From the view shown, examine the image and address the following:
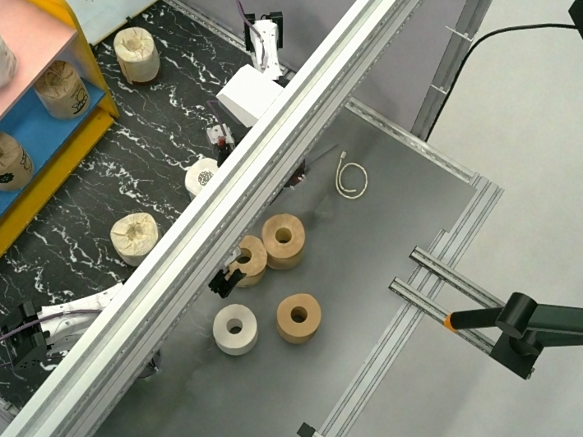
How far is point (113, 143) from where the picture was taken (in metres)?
1.862

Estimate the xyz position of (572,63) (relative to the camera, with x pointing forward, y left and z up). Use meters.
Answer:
(2.881, -1.178, 0.649)

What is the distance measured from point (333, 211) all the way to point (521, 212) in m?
1.138

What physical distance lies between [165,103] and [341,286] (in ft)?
2.305

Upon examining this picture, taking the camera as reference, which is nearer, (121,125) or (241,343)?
(241,343)

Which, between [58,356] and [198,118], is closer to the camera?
[58,356]

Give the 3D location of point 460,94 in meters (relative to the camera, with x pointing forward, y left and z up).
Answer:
(2.816, -0.693, 0.510)

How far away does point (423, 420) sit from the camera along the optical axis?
2.379 meters

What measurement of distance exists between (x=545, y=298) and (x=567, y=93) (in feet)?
2.909

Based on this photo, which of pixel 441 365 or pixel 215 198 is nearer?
pixel 215 198

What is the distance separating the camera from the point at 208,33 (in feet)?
6.522

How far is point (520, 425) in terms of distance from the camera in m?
2.384

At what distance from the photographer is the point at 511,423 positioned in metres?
2.385

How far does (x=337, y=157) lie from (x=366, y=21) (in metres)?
1.035

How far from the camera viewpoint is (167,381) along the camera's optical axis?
5.435 feet

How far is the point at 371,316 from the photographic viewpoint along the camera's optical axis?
1725 millimetres

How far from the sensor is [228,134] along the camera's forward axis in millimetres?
1500

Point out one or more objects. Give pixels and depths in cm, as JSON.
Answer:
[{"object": "brown paper roll", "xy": [69, 105], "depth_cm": 165.7}, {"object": "cream wrapped paper roll", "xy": [138, 63], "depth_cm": 182.0}, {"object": "white roll", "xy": [221, 335], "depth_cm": 159.6}]
